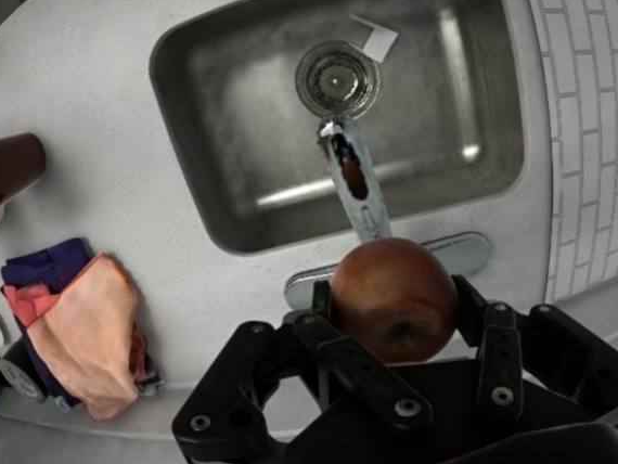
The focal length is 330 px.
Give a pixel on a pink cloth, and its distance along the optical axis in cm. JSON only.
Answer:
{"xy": [34, 301], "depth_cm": 37.9}

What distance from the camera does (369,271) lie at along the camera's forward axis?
0.442 feet

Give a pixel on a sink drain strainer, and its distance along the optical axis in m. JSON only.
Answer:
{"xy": [330, 82], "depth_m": 0.456}

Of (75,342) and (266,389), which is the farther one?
(75,342)

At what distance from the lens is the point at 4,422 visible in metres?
0.456

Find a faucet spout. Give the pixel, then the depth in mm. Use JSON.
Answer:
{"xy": [361, 191], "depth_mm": 188}

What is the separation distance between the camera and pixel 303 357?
114 mm

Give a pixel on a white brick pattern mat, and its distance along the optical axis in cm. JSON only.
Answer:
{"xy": [616, 144], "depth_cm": 28.8}

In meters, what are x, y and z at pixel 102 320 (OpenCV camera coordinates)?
(-0.272, 0.113, 0.364)

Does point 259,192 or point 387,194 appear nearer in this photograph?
point 387,194

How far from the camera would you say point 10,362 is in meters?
0.361

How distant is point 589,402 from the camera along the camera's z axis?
0.211ft

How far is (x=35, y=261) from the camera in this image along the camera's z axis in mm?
372

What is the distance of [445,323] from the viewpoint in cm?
12.9

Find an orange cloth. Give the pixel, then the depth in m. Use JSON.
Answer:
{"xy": [76, 326], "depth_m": 0.350}

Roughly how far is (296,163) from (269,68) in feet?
0.473

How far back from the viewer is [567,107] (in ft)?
0.911

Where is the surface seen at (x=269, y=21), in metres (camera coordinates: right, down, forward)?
(-0.055, -0.282, 0.378)

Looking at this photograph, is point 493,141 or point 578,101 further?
point 493,141

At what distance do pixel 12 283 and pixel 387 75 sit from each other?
2.186 ft

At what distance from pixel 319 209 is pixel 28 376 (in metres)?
0.560

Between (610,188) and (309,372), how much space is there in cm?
46.9
